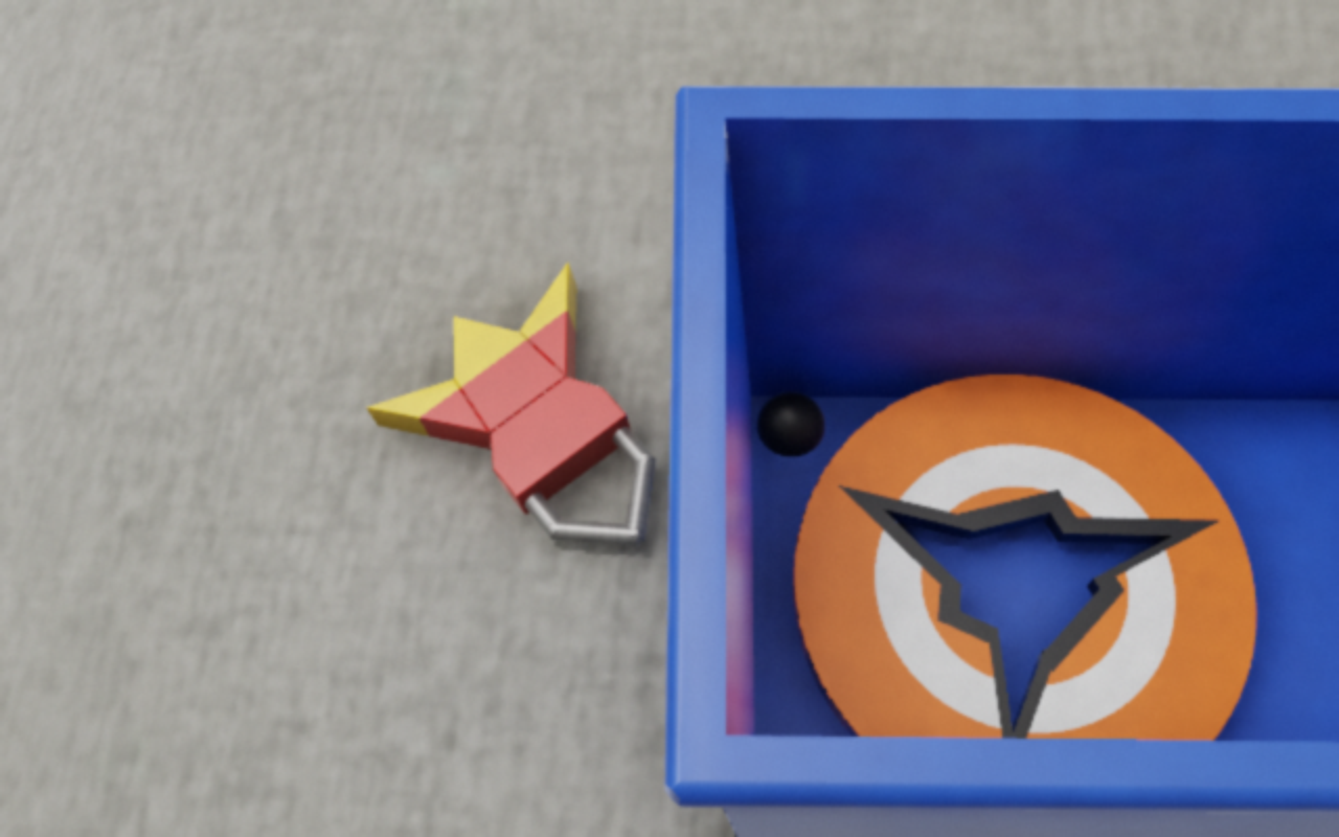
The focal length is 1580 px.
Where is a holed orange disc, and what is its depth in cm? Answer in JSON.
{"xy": [1199, 607], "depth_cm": 21.2}
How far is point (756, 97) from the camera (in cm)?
18.2
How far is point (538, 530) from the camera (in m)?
0.229
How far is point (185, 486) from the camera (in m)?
0.240
